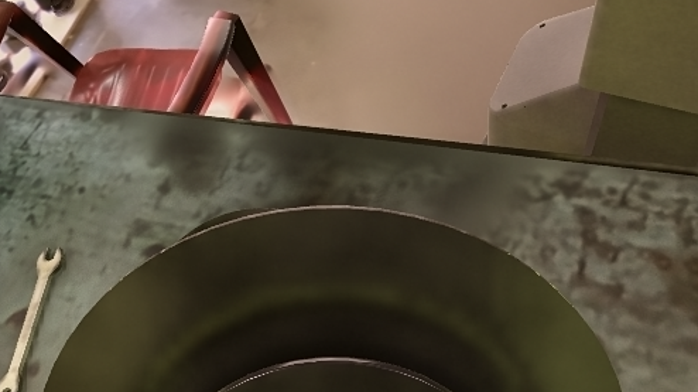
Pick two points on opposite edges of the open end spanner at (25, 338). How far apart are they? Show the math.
Real size ≈ 7.5 cm
Edges: (9, 388), (51, 260)
Size in the image = sqrt((51 - 9)^2 + (388 - 260)^2) = 135 px
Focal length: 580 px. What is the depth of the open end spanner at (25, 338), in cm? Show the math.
Depth = focal length * real size / size in the image = 580 * 7.5 / 135 = 32.2 cm
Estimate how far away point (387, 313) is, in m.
0.098
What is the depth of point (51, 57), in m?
1.232
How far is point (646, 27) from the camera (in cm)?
47.3
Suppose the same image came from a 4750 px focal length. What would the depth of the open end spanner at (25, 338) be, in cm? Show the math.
Depth = focal length * real size / size in the image = 4750 * 7.5 / 135 = 263.9 cm
